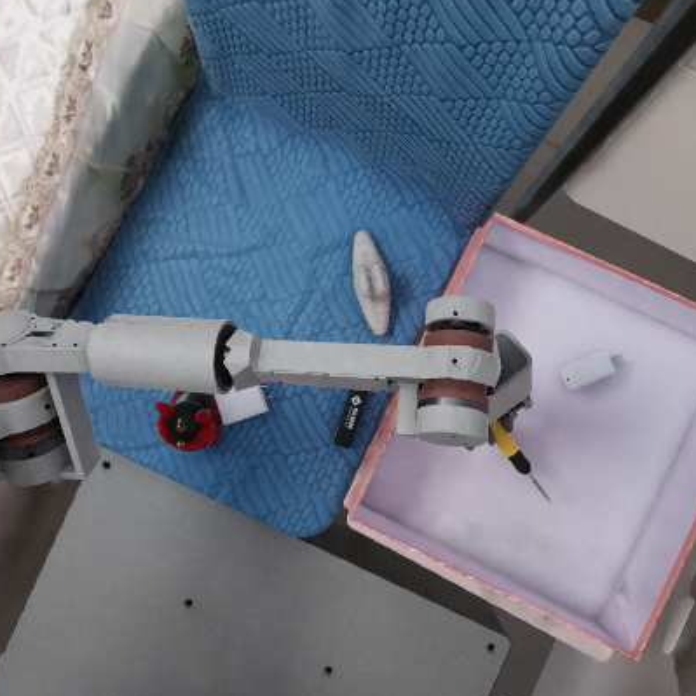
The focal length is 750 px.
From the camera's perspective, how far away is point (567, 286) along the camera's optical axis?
0.863 meters

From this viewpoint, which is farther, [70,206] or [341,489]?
[341,489]

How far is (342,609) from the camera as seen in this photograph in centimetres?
90.4

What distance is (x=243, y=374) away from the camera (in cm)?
51.0

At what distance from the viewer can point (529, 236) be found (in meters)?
0.768

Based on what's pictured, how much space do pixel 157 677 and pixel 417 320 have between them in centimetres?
53.5

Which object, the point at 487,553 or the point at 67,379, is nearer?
the point at 67,379

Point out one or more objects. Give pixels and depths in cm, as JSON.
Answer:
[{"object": "yellow handled screwdriver", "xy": [510, 447], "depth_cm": 79.7}, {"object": "small white charger", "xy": [576, 379], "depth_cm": 81.5}, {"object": "black rectangular bar", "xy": [354, 398], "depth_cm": 85.1}]

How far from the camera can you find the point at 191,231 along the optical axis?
869mm

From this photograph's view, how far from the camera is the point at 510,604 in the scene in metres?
0.852

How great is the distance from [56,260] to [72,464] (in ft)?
0.863

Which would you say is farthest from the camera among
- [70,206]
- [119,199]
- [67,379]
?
[119,199]

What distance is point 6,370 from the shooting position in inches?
21.36

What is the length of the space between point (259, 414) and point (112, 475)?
21.2 centimetres

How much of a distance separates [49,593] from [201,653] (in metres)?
0.202

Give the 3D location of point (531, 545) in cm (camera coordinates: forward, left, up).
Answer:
(84.9, -20.5, -22.1)

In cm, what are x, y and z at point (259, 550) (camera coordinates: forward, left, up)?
(90.8, 10.9, -24.6)

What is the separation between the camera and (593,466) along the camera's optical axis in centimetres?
85.2
